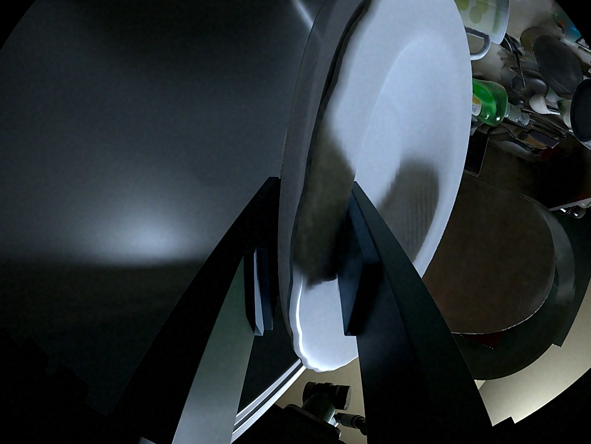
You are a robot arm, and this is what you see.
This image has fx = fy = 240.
Operator: Give the depth of point (130, 152) relative to the camera.
Robot: about 12.4 cm
Operator: What depth would a depth sensor at the camera report for point (49, 271)?
Robot: about 9.0 cm
Operator: Distance from camera to point (421, 45) minus distance to point (186, 388): what is it?
Robot: about 5.4 cm
Operator: what is distance of point (107, 77) to the camera
Robot: about 8.7 cm
Operator: What's the camera's distance to point (171, 81)?
Robot: about 12.6 cm
Operator: Quick one: depth of point (487, 344)?
Robot: about 42.5 cm
